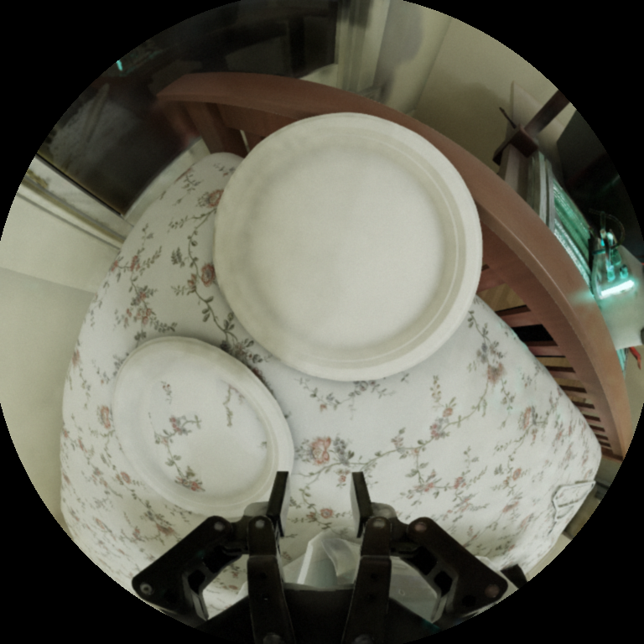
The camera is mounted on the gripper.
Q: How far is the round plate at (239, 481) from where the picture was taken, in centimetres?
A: Seen from the camera, the round plate at (239, 481) lies at a depth of 22.9 centimetres.
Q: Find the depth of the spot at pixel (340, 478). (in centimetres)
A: The distance between the lens and the spot at pixel (340, 478) is 23.4 centimetres.
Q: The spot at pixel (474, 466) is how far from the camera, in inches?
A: In camera coordinates, the spot at pixel (474, 466) has a depth of 9.2 inches.
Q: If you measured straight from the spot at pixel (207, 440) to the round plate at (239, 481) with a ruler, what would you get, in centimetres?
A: In the real scene, the spot at pixel (207, 440) and the round plate at (239, 481) are separated by 6.9 centimetres, point to point.
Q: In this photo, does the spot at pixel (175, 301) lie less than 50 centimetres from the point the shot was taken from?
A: yes
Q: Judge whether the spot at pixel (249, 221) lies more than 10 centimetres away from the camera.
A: yes
